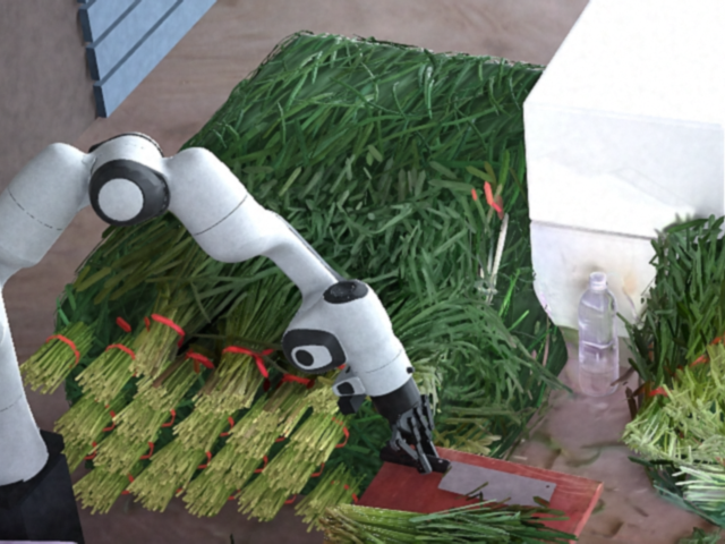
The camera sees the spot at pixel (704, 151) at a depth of 12ft.
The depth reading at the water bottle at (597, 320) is 13ft.
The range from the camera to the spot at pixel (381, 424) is 12ft.
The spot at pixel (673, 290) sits 12ft from the camera.
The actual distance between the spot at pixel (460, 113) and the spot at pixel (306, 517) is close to 3ft.
